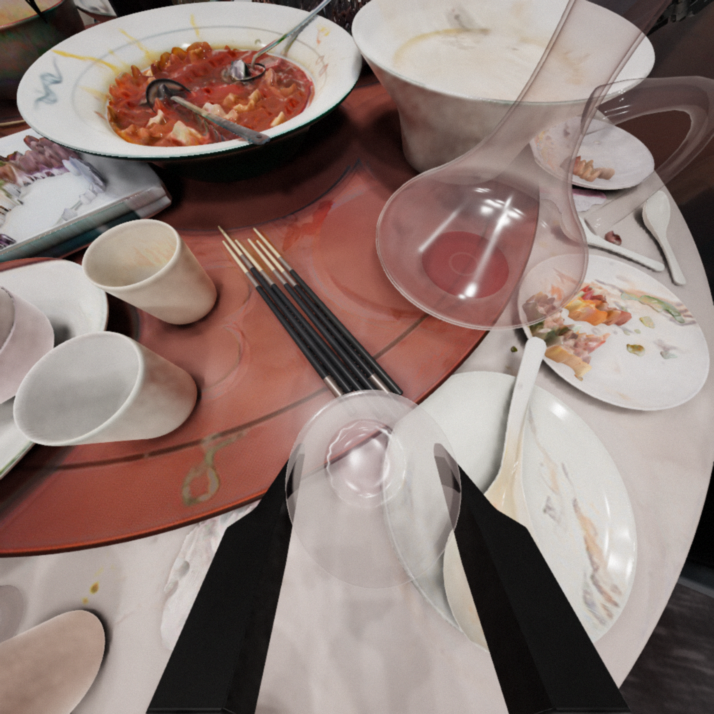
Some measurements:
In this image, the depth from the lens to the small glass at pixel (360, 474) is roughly 12.3 centimeters.
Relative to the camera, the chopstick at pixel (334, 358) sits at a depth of 21.2 centimeters.
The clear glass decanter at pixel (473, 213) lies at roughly 16.7 centimeters from the camera.
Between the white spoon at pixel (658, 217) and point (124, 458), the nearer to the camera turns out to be point (124, 458).
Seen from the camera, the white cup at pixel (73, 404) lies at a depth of 16.1 centimeters.
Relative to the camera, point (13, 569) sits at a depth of 19.7 centimeters.
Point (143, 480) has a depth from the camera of 18.2 centimeters.
